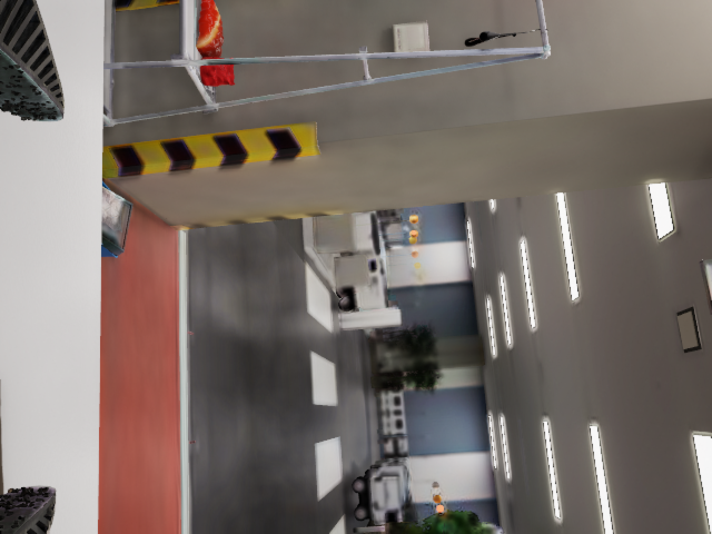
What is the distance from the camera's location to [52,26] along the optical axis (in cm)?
54.2

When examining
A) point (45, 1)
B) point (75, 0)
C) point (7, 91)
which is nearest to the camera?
point (7, 91)

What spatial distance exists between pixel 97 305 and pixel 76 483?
150 mm

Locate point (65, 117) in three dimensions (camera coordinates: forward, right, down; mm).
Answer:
(549, -245, -126)

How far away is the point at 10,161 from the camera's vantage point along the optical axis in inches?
18.42

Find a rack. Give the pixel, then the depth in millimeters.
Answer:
(187, 41), 2007 millimeters

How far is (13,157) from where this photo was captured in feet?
1.550

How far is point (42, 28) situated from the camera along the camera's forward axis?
0.153 m

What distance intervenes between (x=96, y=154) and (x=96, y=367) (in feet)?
0.638

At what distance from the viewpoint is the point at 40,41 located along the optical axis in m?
0.154

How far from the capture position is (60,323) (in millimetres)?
514

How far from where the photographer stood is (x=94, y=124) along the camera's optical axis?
1.964ft

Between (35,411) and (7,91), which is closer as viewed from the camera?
(7,91)

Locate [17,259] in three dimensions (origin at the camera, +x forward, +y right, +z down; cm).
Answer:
(46.6, -24.3, -0.5)

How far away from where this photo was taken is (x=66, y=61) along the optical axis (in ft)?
1.832

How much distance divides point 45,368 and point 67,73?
25.3 cm

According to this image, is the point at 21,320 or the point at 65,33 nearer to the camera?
the point at 21,320
